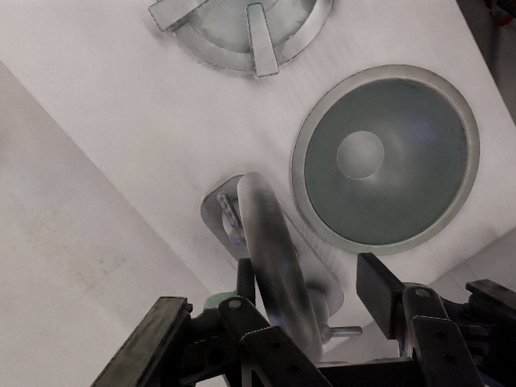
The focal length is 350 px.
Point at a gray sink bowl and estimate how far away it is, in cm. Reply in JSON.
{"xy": [418, 144], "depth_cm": 34.0}
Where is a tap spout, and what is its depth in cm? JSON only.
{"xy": [287, 299], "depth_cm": 13.6}
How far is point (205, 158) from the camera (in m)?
0.28
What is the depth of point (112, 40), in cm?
25.2
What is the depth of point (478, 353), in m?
0.12
